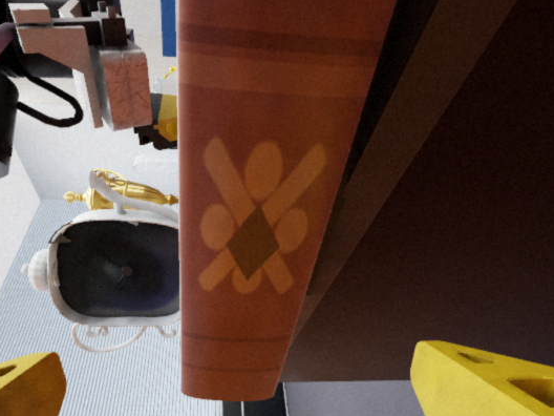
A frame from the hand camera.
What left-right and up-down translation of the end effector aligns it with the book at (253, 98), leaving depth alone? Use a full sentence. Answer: Aiming the tool tip at the book at (253, 98) without moving forward requires 0.3 centimeters to the right and 6.7 centimeters up.
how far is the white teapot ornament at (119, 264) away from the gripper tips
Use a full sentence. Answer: Measured at the fingertips, my distance to the white teapot ornament at (119, 264) is 38.5 centimeters.
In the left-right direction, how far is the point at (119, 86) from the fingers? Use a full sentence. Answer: The arm's lateral step to align the jaws with the point at (119, 86) is 5.9 centimeters to the left.
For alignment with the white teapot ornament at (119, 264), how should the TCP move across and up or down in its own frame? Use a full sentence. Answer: The sideways and vertical offset from the gripper's axis to the white teapot ornament at (119, 264) is 14.9 centimeters to the left and 15.8 centimeters down.
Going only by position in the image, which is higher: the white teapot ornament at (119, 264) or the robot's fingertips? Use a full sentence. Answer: The white teapot ornament at (119, 264) is higher in the image.
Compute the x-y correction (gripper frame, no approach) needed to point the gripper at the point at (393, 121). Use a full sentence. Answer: Pointing the fingers straight at the point at (393, 121) calls for a shift of 6.4 centimeters to the right and 5.5 centimeters up.
